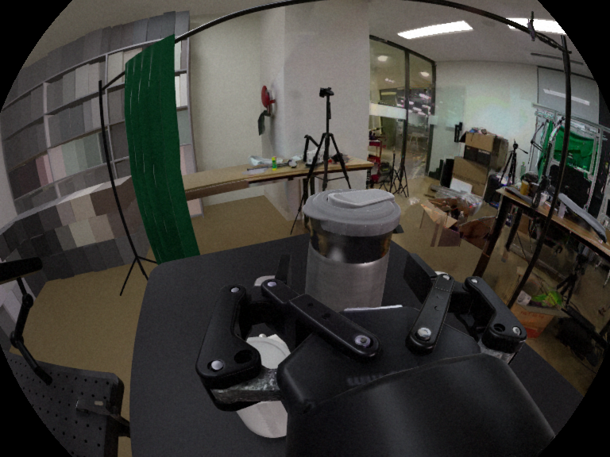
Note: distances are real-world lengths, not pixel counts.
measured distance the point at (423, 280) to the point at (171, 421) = 0.358 meters.
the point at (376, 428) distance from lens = 0.027 meters.
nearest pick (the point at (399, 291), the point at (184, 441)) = The point at (184, 441).
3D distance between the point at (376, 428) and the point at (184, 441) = 0.330 meters.
